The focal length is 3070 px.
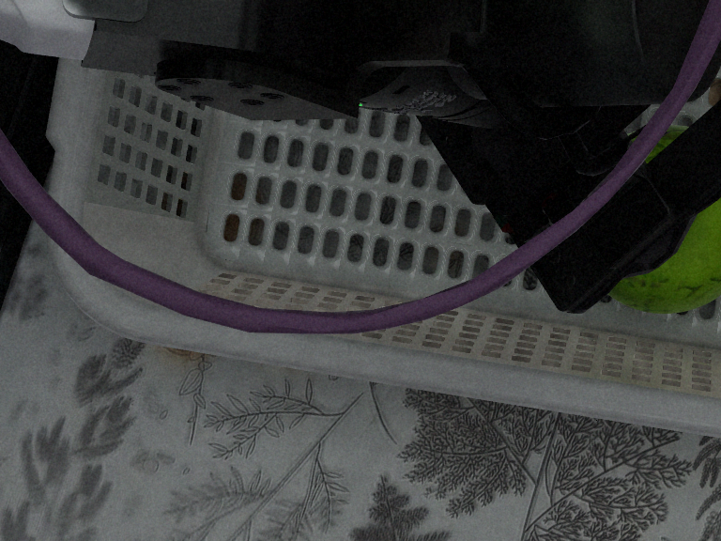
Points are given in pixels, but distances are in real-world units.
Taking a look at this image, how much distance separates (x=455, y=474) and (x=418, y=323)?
7.7cm

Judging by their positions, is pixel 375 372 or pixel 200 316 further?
pixel 375 372

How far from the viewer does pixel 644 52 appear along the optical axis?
31.36 inches

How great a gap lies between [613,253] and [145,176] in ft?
0.766

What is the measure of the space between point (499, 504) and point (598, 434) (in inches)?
1.78

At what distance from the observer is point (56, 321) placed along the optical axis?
1.167 metres

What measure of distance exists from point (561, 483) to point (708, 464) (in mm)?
55

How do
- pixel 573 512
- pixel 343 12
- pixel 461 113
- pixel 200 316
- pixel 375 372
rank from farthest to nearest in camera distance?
1. pixel 573 512
2. pixel 375 372
3. pixel 461 113
4. pixel 343 12
5. pixel 200 316

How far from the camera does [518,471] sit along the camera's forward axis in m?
1.146

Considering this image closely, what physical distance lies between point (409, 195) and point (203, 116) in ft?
0.272

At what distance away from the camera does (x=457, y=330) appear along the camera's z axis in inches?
43.22

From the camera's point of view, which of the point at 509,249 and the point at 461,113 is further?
the point at 509,249

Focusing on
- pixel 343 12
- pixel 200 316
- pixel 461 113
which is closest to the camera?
pixel 200 316

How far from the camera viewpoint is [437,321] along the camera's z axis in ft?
3.638

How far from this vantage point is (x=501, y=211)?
36.96 inches

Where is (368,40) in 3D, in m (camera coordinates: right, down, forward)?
(0.002, -0.061, 0.817)

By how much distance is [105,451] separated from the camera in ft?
3.804

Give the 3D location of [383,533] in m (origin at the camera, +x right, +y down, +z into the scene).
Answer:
(0.009, 0.098, 1.148)

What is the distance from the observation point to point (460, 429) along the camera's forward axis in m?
1.150

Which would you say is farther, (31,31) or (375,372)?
(375,372)

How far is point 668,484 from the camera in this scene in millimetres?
1141

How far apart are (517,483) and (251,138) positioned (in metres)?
0.166

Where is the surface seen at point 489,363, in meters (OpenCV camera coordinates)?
(0.044, 0.032, 1.045)
